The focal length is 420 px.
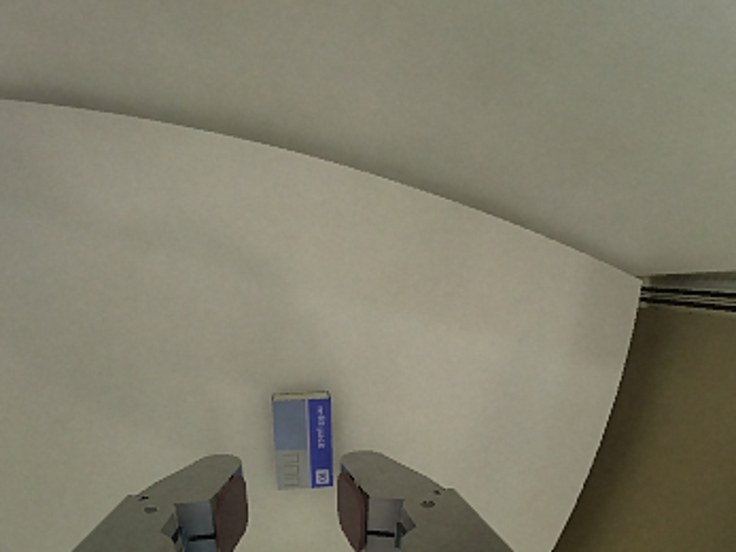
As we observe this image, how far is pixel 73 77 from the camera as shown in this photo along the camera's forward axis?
0.512 feet

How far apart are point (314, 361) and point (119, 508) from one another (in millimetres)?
135

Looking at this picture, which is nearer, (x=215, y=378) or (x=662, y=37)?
(x=662, y=37)

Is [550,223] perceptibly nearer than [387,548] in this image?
No

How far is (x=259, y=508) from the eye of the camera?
0.22 meters

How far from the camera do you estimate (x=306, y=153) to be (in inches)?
8.91

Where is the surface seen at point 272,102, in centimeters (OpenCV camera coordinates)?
(-4.0, -7.6, 16.8)

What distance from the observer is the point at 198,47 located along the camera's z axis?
0.13 metres

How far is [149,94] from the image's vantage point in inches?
6.82

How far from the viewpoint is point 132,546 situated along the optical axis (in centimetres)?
8.9

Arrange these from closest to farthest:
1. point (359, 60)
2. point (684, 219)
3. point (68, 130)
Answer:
point (359, 60), point (684, 219), point (68, 130)

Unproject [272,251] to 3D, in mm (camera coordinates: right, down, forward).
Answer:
(-52, -14, 224)

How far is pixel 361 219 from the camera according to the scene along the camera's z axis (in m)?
0.23

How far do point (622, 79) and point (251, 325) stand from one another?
20.5cm

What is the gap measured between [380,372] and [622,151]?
0.558 feet

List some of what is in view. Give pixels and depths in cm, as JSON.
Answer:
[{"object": "blue staple box", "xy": [310, 444], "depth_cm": 21.3}]

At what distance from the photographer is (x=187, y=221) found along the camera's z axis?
214mm

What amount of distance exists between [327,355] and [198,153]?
137 mm
